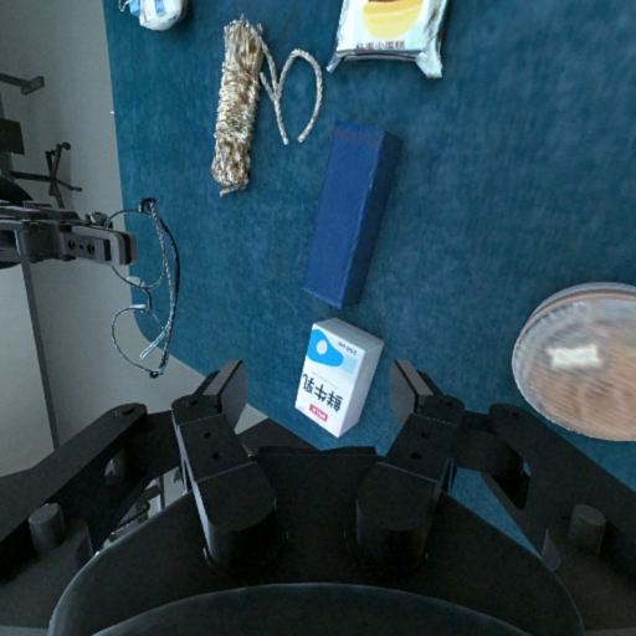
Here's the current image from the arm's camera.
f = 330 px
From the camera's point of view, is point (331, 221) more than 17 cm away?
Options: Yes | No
Yes
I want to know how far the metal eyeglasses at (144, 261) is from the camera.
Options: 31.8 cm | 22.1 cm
22.1 cm
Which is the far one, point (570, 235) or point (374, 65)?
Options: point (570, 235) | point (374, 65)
point (374, 65)
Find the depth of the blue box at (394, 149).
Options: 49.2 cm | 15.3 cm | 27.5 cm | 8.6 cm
27.5 cm
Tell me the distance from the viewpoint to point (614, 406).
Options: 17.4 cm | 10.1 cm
17.4 cm
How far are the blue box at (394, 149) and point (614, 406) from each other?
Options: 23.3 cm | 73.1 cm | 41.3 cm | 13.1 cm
23.3 cm
